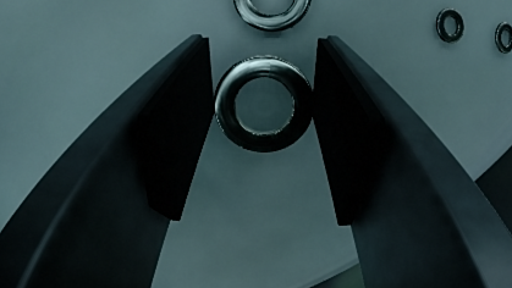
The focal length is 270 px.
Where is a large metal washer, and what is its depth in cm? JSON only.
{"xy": [292, 129], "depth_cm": 9.8}
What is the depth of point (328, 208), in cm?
15.1
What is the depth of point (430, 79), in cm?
12.6
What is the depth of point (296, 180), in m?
0.145
